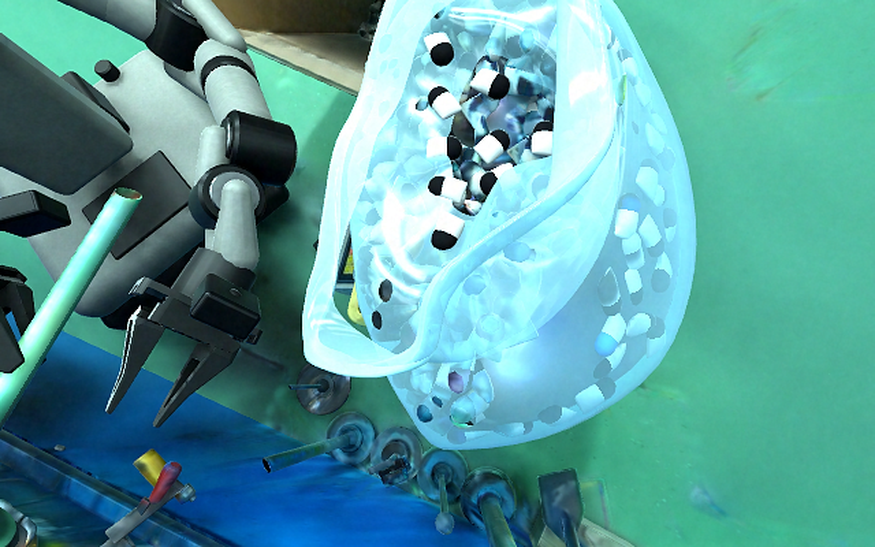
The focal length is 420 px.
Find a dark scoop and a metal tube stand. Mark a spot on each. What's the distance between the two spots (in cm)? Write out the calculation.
Dark scoop: pixel (559, 492), depth ≈ 76.3 cm
Metal tube stand: pixel (492, 499), depth ≈ 76.9 cm
Difference in the image plane ≈ 12.3 cm
Depth difference = 76.9 - 76.3 = 0.6 cm
Straight-line distance = sqrt(difference in the image plane^2 + depth difference^2) = sqrt(12.3^2 + 0.6^2) = 12.3 cm
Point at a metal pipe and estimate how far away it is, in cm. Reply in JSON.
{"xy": [49, 323], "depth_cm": 35.1}
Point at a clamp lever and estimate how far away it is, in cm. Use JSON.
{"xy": [164, 476], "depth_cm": 38.2}
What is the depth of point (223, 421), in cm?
83.4
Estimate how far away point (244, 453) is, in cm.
71.6
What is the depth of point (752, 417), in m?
0.858
